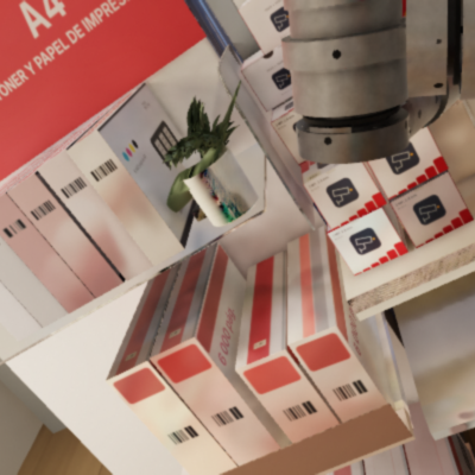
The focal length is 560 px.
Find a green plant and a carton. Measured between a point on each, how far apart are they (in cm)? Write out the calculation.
Green plant: at (222, 203), depth ≈ 84.8 cm
Carton: at (64, 229), depth ≈ 90.6 cm
Offset in the image plane ≈ 25.6 cm
Depth offset = 90.6 - 84.8 = 5.8 cm
Total distance = √(offset in the image plane² + depth offset²) = √(25.6² + 5.8²) = 26.2 cm
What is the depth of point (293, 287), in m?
1.084
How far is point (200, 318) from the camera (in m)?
1.018
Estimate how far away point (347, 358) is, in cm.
94.6
